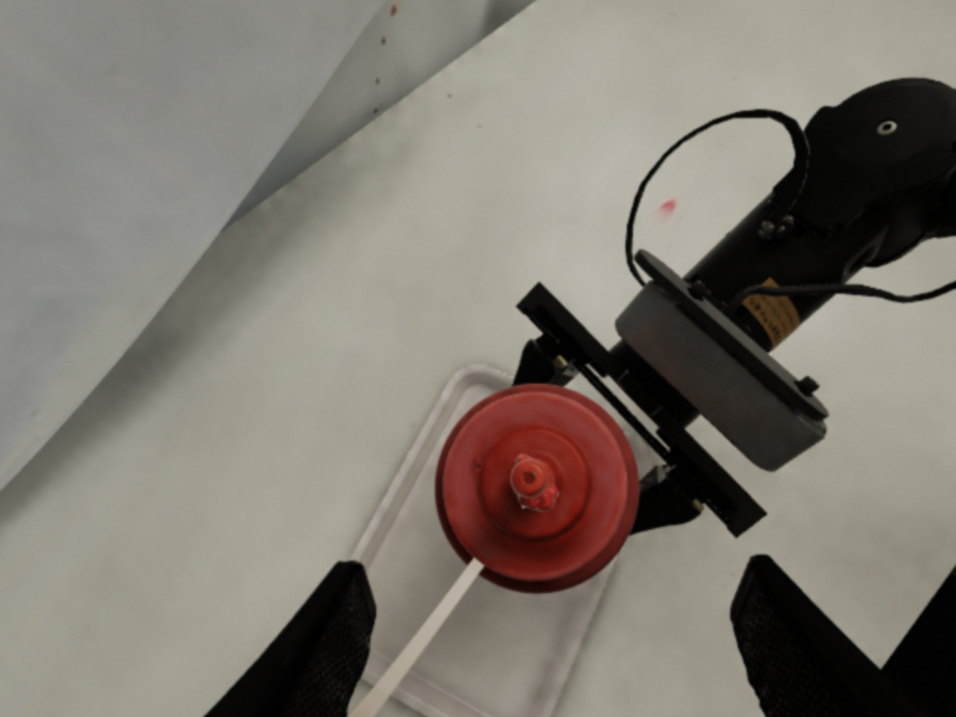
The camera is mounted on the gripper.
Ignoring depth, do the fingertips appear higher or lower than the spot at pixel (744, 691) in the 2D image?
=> The fingertips are higher in the 2D image.
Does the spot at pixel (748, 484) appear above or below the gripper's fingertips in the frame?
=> The spot at pixel (748, 484) appears above the gripper's fingertips in the frame.
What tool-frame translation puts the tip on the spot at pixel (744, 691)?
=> Go 0.156 m right, 0.271 m down and 0.096 m forward.
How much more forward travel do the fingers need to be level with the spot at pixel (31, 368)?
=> It's 0.189 m.
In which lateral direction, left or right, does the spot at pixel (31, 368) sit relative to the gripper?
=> It's left for the spot at pixel (31, 368).
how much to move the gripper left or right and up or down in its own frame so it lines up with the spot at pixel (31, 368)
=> The sideways and vertical offset from the gripper's axis to the spot at pixel (31, 368) is 0.350 m left and 0.038 m down.
